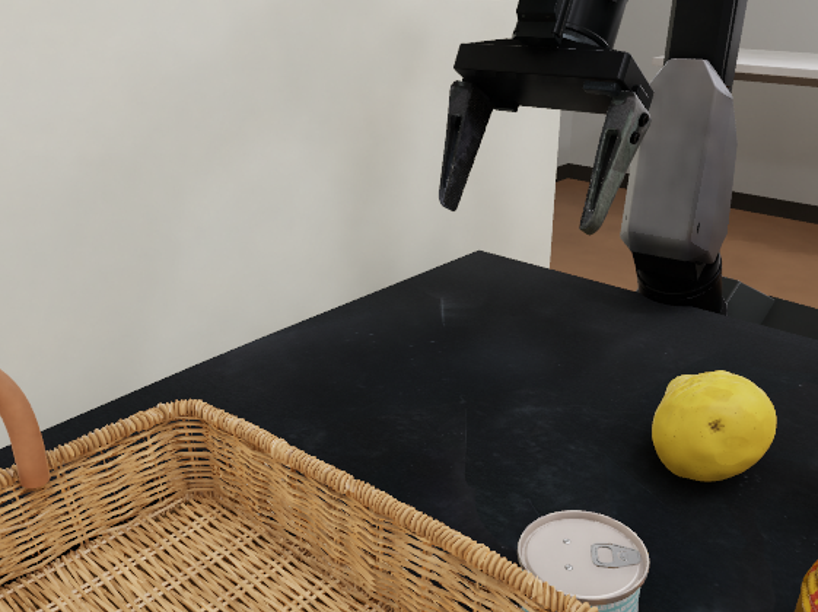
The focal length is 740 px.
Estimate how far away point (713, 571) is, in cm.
38.3
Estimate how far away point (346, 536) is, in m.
0.35
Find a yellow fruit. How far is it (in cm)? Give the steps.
Position in the image: (704, 440)
Opposite edges: (651, 425), (775, 425)
Size in pixels = 775 - 651 = 124 px
True size ≈ 6.9 cm
Depth = focal length * true size / size in pixels = 740 * 6.9 / 124 = 41.2 cm
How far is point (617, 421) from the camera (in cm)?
51.3
